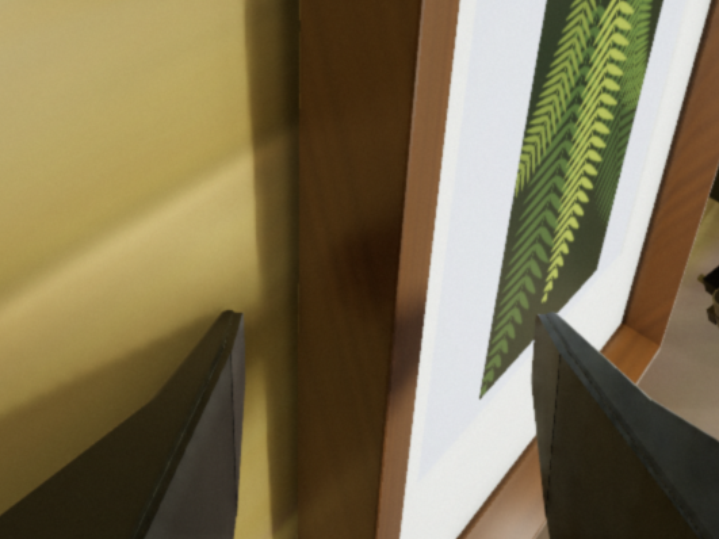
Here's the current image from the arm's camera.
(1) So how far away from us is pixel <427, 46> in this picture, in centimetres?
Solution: 9.3 centimeters
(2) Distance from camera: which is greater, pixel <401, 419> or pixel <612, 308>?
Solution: Pixel <612, 308>
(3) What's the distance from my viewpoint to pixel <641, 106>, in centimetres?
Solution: 24.9 centimeters
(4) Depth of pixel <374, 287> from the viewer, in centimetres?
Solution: 11.3 centimeters
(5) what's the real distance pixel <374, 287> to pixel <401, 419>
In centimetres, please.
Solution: 2.6 centimeters
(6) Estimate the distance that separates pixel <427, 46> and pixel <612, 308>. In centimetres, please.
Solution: 25.1 centimeters
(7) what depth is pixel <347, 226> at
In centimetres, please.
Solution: 11.1 centimeters
